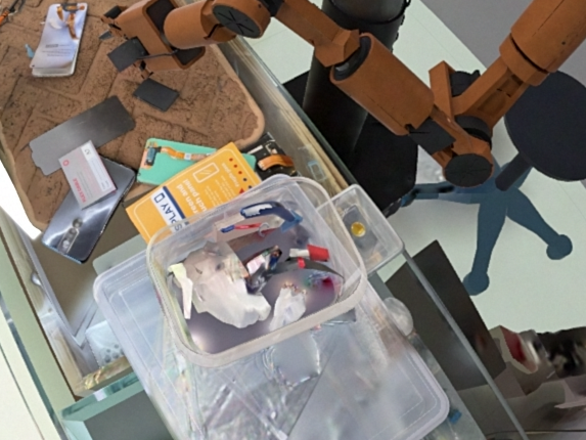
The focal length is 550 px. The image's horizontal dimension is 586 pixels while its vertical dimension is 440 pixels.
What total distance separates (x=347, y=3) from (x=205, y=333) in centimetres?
61.1

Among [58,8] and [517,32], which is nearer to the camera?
[517,32]

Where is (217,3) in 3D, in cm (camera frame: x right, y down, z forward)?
(-5.8, -17.8, 42.5)

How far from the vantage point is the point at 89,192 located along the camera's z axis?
75.4 cm

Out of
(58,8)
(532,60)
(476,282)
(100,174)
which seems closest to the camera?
(532,60)

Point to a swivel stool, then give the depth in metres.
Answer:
[576, 125], 1.386 metres

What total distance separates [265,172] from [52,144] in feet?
1.102

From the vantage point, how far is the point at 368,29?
0.931 meters

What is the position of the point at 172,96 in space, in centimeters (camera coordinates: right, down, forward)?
(-19.0, -19.6, 83.9)

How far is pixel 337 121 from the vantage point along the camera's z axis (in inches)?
47.97

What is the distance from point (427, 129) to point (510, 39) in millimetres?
132

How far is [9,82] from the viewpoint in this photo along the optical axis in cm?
82.4

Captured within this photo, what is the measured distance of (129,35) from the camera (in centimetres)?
58.5

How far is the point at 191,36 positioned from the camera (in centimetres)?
48.4

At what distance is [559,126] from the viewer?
4.517 feet

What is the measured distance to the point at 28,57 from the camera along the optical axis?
0.846 metres

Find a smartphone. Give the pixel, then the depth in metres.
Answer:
(68,224), 0.738 metres

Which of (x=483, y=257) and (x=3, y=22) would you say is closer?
(x=3, y=22)

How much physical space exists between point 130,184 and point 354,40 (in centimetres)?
43.9
